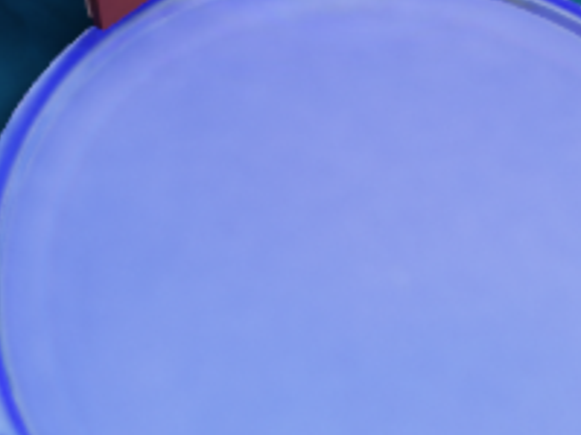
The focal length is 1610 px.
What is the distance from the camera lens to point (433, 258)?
1.301 feet

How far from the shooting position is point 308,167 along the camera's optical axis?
0.406 metres

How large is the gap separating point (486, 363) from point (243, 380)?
0.058 m

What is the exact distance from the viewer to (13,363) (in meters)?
0.364

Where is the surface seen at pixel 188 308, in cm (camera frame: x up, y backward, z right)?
(-2.1, -38.0, -2.4)

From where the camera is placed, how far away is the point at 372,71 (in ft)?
1.395

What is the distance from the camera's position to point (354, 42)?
0.430 metres

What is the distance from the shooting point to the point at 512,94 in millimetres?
427

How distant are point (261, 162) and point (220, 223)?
0.070ft

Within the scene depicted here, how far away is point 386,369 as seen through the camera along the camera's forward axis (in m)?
0.378

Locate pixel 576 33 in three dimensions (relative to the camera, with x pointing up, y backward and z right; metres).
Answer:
(0.050, -0.439, 0.078)

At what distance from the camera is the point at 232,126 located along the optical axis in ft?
1.343
